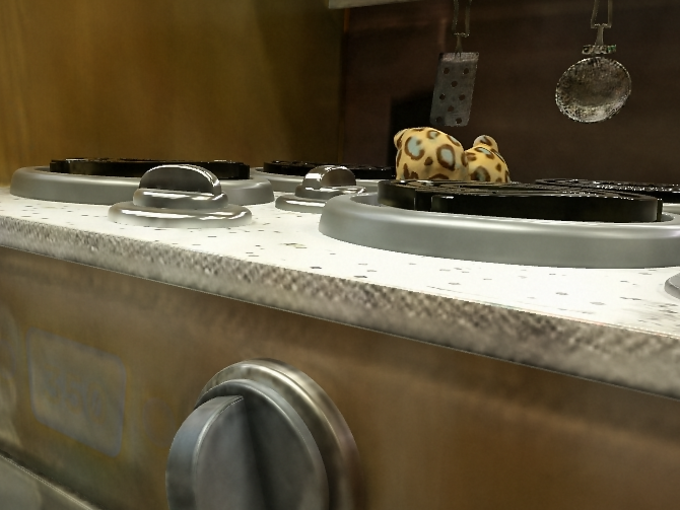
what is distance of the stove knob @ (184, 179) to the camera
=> The distance from the camera to the stove knob @ (184, 179) is 268 millimeters.
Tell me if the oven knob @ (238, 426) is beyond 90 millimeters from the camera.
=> Yes.
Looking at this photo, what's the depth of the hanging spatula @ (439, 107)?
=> The distance from the camera to the hanging spatula @ (439, 107) is 507 millimeters.
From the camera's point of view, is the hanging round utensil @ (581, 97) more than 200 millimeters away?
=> Yes.
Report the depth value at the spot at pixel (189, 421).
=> As far as I can tell, the spot at pixel (189, 421) is 177 millimeters from the camera.
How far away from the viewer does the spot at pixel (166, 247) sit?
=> The spot at pixel (166, 247) sits 210 millimeters from the camera.
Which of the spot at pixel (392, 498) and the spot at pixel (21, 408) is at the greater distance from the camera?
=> For the spot at pixel (392, 498) versus the spot at pixel (21, 408), the deeper object is the spot at pixel (21, 408).
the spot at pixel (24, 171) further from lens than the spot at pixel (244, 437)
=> Yes.
